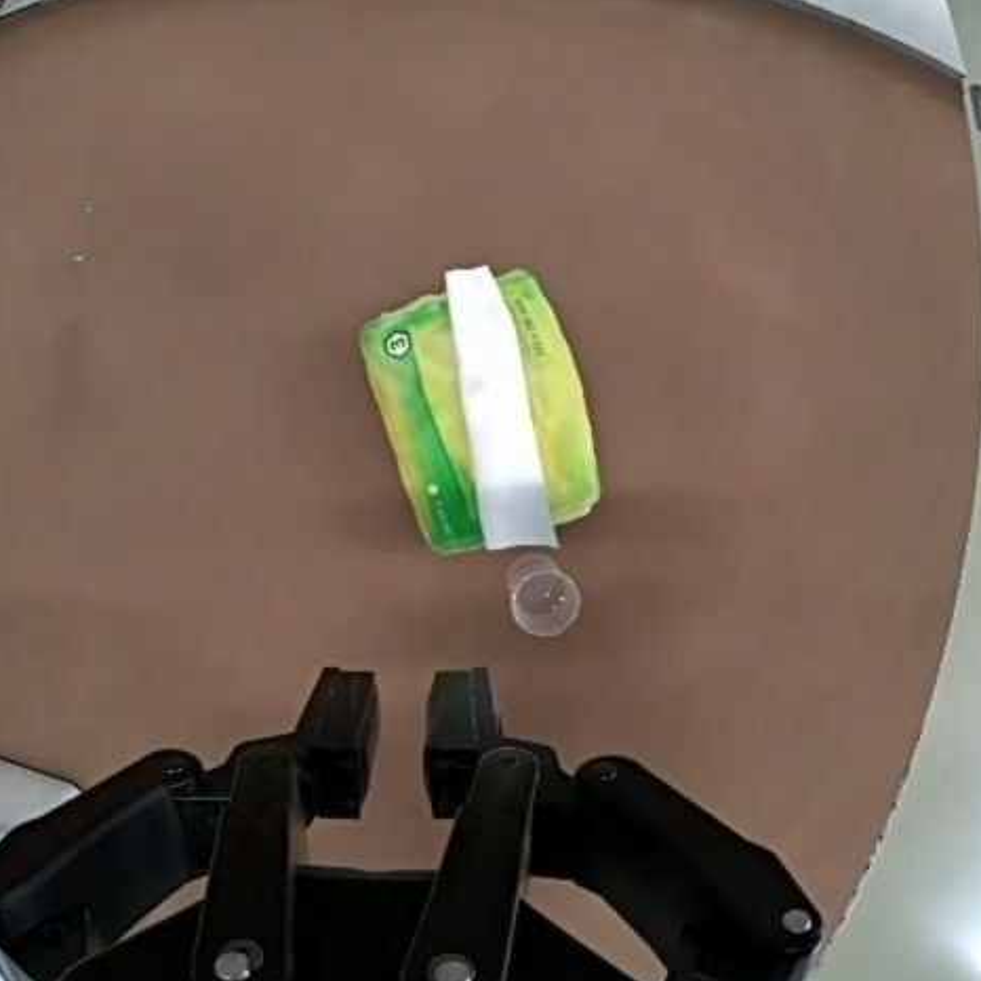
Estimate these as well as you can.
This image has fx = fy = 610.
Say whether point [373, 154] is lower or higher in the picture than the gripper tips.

higher

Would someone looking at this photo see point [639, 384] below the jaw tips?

no

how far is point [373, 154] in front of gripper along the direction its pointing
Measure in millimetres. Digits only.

200

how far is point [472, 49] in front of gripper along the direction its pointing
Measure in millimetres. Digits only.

198

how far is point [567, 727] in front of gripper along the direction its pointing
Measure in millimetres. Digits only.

215

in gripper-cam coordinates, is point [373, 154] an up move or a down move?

up

